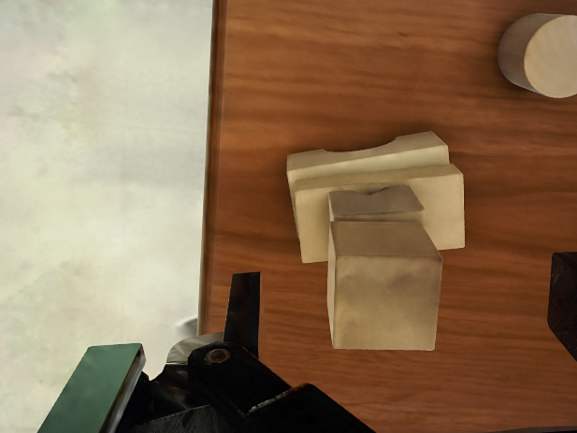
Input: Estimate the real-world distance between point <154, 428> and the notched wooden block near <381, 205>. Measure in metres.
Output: 0.117
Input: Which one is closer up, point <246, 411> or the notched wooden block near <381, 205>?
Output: point <246, 411>
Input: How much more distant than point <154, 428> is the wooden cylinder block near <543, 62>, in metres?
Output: 0.115
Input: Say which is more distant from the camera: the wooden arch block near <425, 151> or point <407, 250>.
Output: wooden arch block near <425, 151>
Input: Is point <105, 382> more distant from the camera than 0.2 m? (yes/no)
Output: No.
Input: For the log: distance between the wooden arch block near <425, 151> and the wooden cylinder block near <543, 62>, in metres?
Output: 0.051
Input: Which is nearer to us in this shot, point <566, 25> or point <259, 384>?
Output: point <259, 384>
